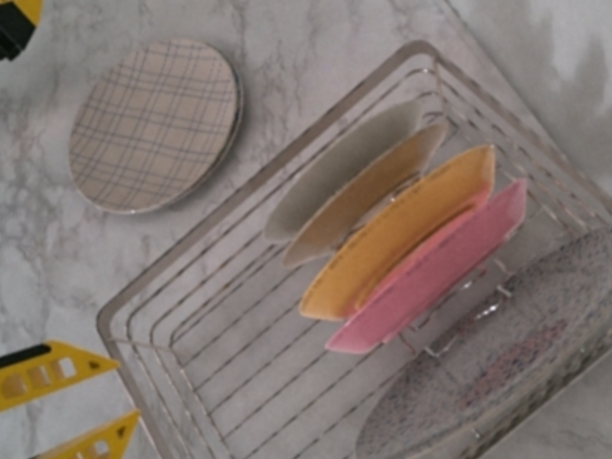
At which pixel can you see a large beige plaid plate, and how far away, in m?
[128,116], 0.775 m

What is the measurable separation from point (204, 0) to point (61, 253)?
38.8 cm

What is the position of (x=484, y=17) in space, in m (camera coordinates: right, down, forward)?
(0.176, -0.208, 0.563)

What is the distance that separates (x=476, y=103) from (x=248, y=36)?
0.322 m

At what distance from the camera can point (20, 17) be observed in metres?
0.747

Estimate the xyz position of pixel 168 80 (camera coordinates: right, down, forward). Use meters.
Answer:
(-0.173, -0.189, 0.770)

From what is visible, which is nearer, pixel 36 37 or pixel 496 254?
pixel 496 254

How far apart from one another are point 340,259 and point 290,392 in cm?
24.0

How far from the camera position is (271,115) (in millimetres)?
704

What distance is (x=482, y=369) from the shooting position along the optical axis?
365mm

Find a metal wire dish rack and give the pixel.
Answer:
(170, 256)

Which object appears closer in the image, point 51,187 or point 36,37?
point 51,187

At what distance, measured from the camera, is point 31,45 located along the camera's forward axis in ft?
3.088

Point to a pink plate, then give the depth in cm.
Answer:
[385,320], 36.7 cm

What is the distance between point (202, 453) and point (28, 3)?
57.6 centimetres

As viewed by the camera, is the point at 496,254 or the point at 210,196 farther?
the point at 210,196

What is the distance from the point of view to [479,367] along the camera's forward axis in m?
0.373

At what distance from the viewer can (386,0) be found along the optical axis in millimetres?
697

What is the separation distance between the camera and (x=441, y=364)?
44.9cm

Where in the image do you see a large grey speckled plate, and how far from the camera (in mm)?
(474, 372), 372 mm

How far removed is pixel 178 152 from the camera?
28.26 inches

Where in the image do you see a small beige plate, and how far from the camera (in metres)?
[329, 217], 0.425 metres
